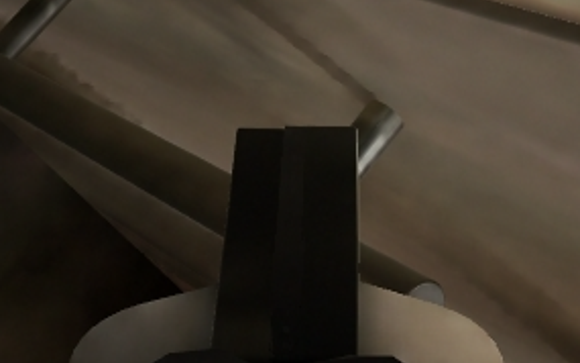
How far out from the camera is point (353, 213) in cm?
10.8

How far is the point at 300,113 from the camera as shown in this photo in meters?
0.275

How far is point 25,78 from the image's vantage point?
0.977ft

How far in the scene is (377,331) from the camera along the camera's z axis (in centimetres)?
9.9

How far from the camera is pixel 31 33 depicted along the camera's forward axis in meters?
0.322

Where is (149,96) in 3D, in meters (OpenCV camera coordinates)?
(-0.044, -0.027, 0.376)

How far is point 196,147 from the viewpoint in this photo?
1.289 ft

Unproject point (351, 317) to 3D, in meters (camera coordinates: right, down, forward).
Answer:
(0.005, 0.011, 0.095)

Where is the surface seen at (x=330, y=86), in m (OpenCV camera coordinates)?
(0.008, -0.020, 0.244)

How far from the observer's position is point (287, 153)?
0.116m

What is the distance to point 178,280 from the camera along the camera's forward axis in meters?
0.827

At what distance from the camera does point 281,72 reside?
0.848 feet
